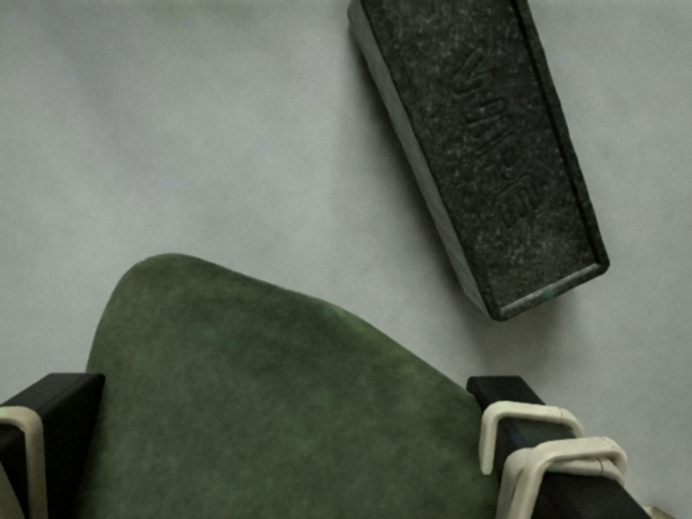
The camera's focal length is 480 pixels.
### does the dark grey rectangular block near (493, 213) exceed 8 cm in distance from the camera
Yes.

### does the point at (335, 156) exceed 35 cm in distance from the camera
No.

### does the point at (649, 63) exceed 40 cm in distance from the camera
No.

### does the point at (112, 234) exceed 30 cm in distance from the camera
No.

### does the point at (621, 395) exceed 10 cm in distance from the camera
Yes.

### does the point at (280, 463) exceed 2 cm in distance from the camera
Yes.

